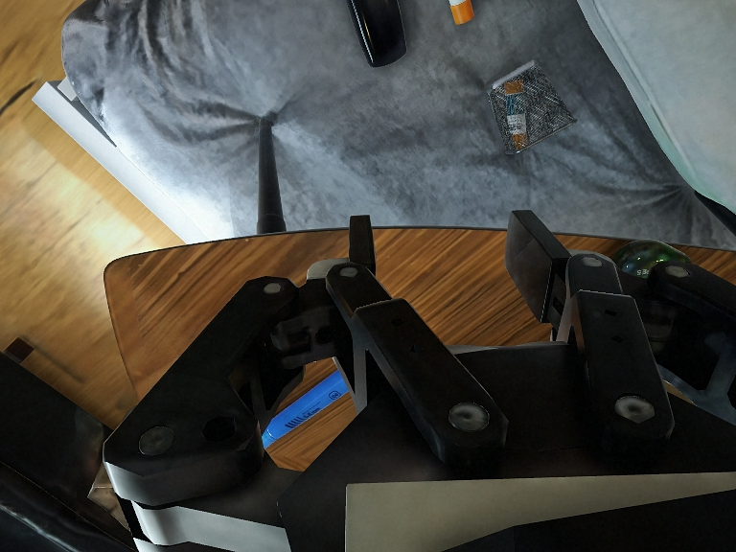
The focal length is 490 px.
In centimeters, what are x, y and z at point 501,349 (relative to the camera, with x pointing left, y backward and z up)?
(-2.7, -10.0, -1.5)

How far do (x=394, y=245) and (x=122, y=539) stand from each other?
4.871 ft

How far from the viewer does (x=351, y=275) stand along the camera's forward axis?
121 mm

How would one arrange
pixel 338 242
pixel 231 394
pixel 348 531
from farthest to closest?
pixel 338 242 → pixel 231 394 → pixel 348 531

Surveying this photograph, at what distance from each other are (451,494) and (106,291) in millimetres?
341

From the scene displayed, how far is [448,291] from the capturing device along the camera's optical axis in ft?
1.149

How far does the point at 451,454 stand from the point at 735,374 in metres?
0.075

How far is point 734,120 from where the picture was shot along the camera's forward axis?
59.3cm

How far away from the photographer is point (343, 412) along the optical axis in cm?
39.9

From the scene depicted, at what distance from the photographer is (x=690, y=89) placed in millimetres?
589

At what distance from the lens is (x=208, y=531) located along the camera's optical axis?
7.7 cm

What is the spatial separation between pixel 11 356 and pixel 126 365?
1.408 metres

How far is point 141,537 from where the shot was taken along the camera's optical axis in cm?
8.2

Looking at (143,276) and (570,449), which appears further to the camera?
(143,276)

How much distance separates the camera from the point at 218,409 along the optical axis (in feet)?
0.269

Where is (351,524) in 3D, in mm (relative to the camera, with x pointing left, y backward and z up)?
(2, -63, -32)

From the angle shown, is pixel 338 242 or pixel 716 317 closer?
pixel 716 317

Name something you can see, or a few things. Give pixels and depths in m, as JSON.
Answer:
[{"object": "blue cylinder", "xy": [310, 402], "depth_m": 0.373}, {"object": "black glasses case", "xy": [374, 39], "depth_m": 0.676}, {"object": "container", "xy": [494, 102], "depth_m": 0.734}]
